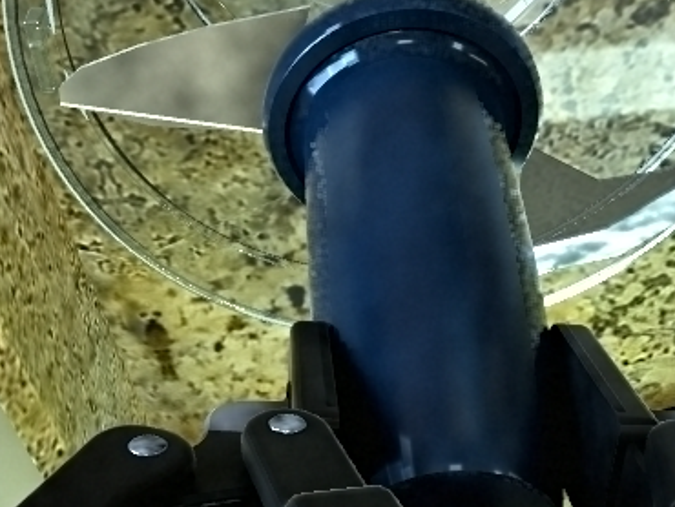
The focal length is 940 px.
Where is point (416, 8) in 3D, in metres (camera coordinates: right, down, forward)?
(0.016, -0.051, 0.203)

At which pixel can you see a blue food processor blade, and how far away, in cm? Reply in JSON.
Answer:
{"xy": [418, 247], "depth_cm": 16.3}

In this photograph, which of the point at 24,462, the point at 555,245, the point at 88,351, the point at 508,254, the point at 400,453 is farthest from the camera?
the point at 88,351

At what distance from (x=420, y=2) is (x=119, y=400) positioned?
1.237ft

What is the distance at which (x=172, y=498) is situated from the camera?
4.34 inches

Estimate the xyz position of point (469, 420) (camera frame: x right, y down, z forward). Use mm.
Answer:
(19, 25, 139)

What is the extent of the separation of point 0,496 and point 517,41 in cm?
30.7

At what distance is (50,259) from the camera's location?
1.447 ft

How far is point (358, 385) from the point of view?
150mm

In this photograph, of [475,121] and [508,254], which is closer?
[508,254]

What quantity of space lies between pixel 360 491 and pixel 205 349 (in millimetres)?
447

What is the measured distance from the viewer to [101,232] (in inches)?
18.80

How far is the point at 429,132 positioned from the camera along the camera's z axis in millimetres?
186

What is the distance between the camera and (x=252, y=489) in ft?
0.383

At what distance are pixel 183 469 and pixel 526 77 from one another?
0.447 feet

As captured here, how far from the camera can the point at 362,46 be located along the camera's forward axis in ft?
0.682

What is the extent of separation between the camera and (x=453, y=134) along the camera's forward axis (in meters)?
0.187

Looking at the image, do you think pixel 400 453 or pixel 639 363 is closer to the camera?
pixel 400 453
